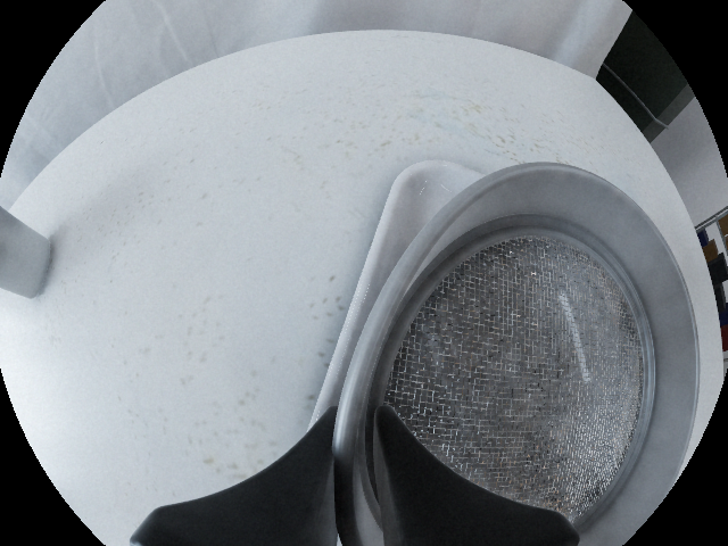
the silver metal sieve seen at <587, 200> camera depth	93 mm
depth of the spot at pixel <294, 113>	153 mm
farther target (the spot at pixel <154, 166>, the spot at pixel <381, 255>)	the spot at pixel <154, 166>
farther from camera (the spot at pixel <331, 382> vs the spot at pixel <471, 54>)	the spot at pixel <471, 54>
